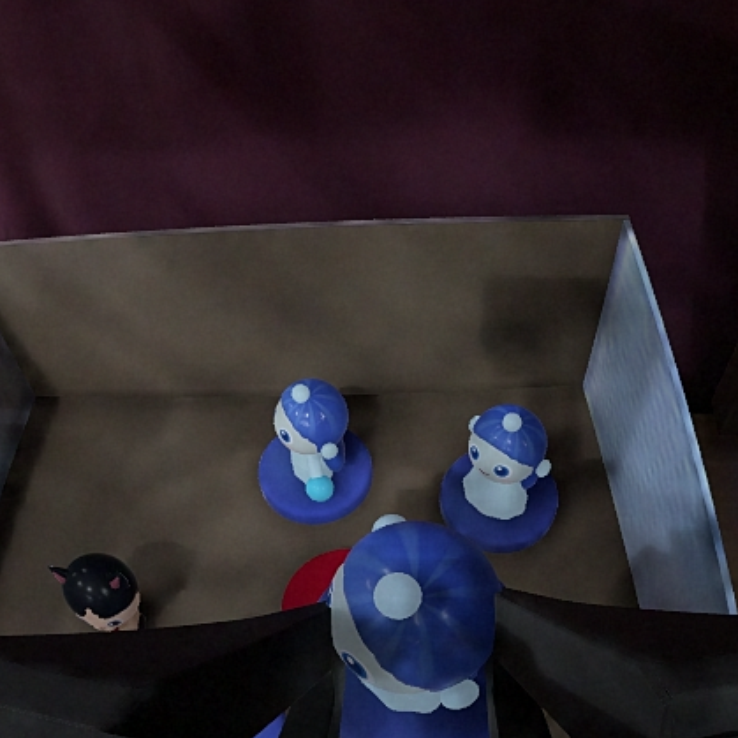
Question: From the jaws, how far left or right is the blue hatted figurine at (310, 420)?
Answer: 37mm to the left

Question: What lateral offset separates the black haired figurine at (106, 603) from the gripper's fingertips?
Answer: 97mm to the left

Question: how far do I still have to push forward to be even with the blue hatted figurine at (310, 420)
Answer: 118mm

Question: camera view, up or down, to get the fingers pointed at the blue hatted figurine at (310, 420)
Answer: up

